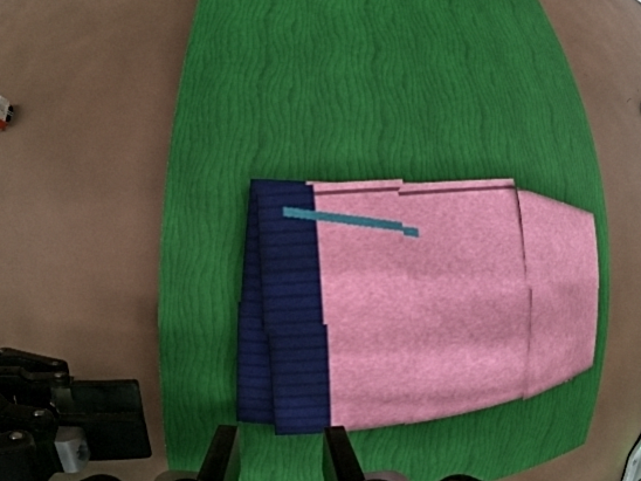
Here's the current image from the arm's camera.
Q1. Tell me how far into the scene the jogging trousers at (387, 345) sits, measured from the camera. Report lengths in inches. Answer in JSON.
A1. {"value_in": 6.6}

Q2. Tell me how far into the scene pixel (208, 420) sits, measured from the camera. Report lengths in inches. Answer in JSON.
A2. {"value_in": 6.8}

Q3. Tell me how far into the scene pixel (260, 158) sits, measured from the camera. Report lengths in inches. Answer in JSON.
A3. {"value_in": 7.5}

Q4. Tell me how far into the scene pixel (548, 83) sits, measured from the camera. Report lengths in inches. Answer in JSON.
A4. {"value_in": 8.4}

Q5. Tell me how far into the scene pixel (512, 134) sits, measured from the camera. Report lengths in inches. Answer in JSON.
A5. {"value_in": 8.0}

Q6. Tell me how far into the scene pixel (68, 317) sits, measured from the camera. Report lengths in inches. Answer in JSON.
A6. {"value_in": 9.6}

